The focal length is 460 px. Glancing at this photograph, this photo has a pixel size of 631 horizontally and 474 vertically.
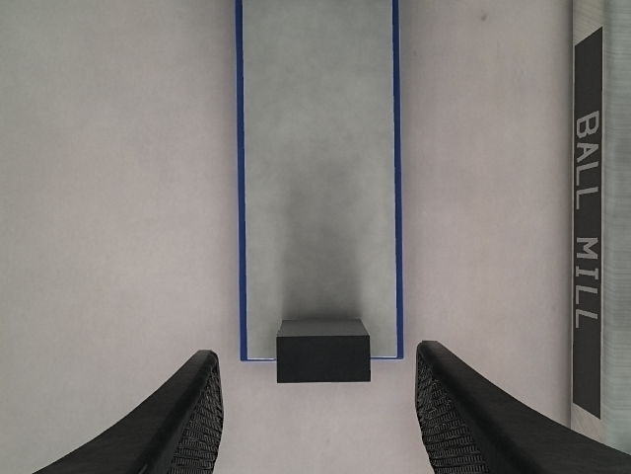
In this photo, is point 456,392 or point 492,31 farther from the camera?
point 492,31

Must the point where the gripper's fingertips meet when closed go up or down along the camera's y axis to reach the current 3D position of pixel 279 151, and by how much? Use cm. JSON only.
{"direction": "up", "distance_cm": 6.3}

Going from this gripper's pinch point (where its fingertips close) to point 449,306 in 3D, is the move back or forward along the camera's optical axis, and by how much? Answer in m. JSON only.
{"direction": "forward", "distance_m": 0.049}

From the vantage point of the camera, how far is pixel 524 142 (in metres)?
0.170

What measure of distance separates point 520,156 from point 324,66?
0.082 metres

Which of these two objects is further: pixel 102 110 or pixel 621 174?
pixel 102 110

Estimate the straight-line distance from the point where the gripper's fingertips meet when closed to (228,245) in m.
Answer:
0.067

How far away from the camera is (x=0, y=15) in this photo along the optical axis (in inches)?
6.60

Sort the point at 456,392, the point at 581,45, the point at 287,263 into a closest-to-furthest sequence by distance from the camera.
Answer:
the point at 456,392 → the point at 287,263 → the point at 581,45

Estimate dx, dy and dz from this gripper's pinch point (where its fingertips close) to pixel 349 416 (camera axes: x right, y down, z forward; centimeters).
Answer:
(1.2, 2.9, 4.8)

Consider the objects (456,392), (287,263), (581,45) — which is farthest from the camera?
(581,45)

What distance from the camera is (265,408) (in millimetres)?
169

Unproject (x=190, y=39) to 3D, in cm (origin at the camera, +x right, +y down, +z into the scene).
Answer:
(-4.6, -7.3, 16.8)

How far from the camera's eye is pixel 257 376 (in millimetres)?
169

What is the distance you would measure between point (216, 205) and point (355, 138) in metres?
0.060

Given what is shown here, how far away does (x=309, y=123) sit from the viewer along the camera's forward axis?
0.140 m

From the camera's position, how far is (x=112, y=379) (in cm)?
16.8

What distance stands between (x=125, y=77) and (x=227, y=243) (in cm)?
7.2

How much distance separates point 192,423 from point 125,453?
0.069 feet

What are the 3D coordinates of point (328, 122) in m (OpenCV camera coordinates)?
(0.004, -0.035, 0.140)

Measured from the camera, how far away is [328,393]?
16.9 centimetres

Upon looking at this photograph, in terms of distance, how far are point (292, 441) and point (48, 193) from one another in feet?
0.420

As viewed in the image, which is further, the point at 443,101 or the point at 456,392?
the point at 443,101

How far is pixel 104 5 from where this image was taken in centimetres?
16.8

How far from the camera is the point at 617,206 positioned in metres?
0.148

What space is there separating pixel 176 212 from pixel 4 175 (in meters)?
0.065

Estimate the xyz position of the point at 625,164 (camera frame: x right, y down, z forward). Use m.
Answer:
(0.100, -0.023, 0.148)
